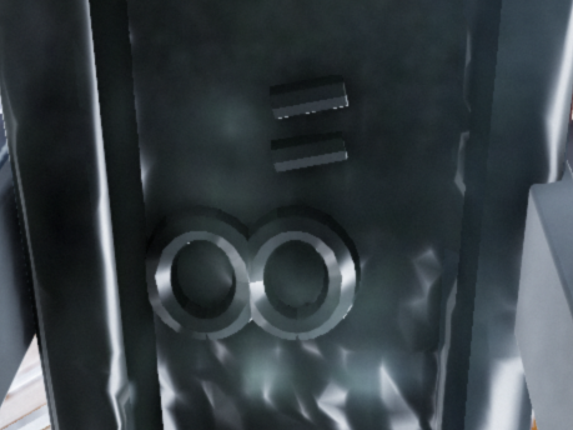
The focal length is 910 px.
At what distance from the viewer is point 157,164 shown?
81 millimetres

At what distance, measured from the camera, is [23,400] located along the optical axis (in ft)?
1.279

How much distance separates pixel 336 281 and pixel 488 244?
0.56 inches

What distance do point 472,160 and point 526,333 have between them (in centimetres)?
1.5

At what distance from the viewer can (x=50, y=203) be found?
7.4 centimetres

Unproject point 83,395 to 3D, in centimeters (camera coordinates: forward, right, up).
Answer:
(8.3, -1.8, -1.6)

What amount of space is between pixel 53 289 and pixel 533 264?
0.040 meters

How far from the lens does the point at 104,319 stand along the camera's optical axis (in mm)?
79

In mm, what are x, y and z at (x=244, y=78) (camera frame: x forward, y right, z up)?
(77, -4, 12)

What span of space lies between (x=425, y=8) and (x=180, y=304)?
3.5 centimetres

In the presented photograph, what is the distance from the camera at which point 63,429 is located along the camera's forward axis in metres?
0.085

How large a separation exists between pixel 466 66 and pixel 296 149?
0.016m

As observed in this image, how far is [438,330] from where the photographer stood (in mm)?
87

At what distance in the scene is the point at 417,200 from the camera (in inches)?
3.20

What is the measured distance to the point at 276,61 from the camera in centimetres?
7.6

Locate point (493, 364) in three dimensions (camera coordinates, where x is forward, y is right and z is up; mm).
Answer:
(85, 19, -14)

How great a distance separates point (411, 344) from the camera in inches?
3.48
